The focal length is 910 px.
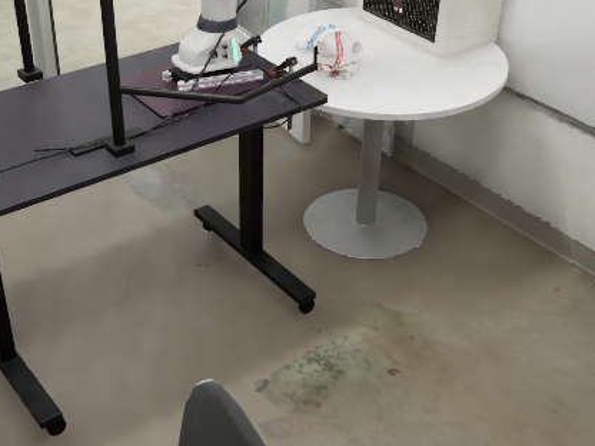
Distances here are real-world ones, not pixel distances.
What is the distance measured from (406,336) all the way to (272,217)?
33.29 inches

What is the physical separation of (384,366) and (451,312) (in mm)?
389

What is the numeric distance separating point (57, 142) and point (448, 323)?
4.911 ft

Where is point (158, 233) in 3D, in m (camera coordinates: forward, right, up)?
(3.609, -0.551, -0.042)

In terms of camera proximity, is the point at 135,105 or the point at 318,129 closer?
the point at 135,105

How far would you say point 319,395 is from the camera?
2.921 meters

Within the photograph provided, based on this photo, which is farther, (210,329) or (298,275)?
(298,275)

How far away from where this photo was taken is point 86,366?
2987 millimetres

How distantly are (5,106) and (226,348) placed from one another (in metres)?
1.064

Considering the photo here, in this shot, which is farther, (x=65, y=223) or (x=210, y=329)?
(x=65, y=223)

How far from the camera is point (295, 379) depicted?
2.974 meters

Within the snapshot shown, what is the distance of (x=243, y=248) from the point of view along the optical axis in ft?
10.982

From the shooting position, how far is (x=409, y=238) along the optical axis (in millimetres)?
3625

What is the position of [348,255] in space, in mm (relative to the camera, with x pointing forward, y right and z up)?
(3521, 195, -123)

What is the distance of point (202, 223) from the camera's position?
367.6 cm

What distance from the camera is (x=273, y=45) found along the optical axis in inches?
131.56

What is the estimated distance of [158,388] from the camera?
9.579ft

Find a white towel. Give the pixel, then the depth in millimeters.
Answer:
(336,47), 3110 millimeters
